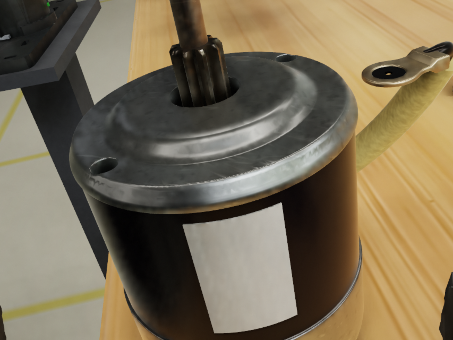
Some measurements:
side offset from the fingertips to the point at (398,45) = right 11.7 cm
range to the point at (217,116) from gripper tips = 4.1 cm
jaw tips to the point at (65,82) forward along the gripper's axis = 40.8 cm
the point at (65,82) left-right offset relative to the gripper = left 16.3 cm
